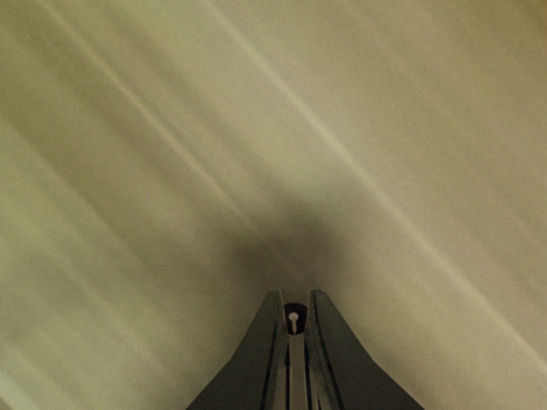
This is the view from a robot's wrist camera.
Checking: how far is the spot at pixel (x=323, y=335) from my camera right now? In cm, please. approx. 7.2 centimetres
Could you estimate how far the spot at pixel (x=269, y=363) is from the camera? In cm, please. approx. 6.3 centimetres
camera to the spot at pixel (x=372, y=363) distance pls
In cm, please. approx. 6.2 centimetres
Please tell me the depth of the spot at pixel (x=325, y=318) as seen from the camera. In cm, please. approx. 8.0 centimetres
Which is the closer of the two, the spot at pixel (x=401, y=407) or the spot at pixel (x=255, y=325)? the spot at pixel (x=401, y=407)
